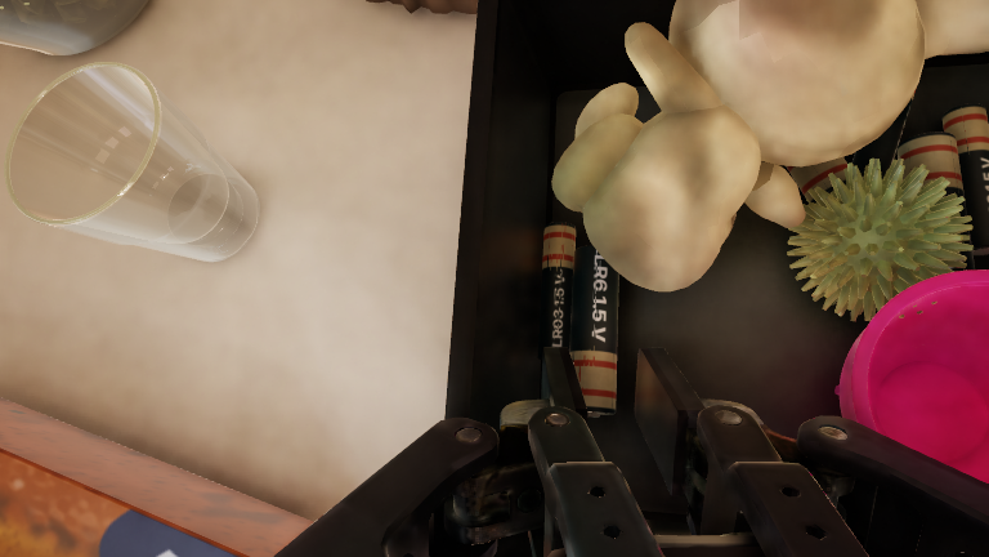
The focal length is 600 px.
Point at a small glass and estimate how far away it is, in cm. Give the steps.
Location: (71, 161)
Opposite edges: (117, 243), (158, 88)
Apparent span = sqrt((158 - 117)**2 + (243 - 88)**2) = 160 px
Physical span ~ 4.8 cm
Depth = focal length * physical span / apparent span = 600 * 4.8 / 160 = 18.0 cm
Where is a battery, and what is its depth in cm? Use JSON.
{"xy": [558, 293], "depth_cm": 18.2}
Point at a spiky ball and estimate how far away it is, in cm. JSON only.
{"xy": [907, 224], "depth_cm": 15.1}
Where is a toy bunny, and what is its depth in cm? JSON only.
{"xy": [800, 74], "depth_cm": 13.1}
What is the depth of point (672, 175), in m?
0.14
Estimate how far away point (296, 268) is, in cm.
21.9
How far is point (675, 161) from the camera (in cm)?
13.7
